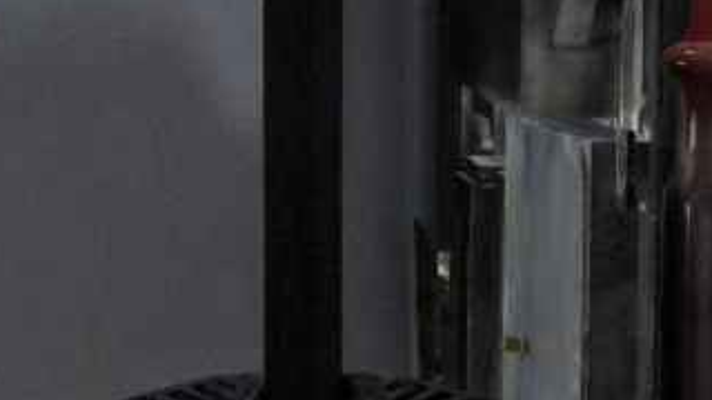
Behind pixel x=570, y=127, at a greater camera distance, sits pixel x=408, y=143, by 0.18m.
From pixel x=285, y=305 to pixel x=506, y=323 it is 0.18m.
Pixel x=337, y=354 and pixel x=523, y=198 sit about 0.16m from each other.
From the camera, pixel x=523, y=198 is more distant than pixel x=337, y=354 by 0.16m.
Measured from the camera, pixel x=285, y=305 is 0.18m away.
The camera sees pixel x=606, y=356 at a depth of 0.29m.
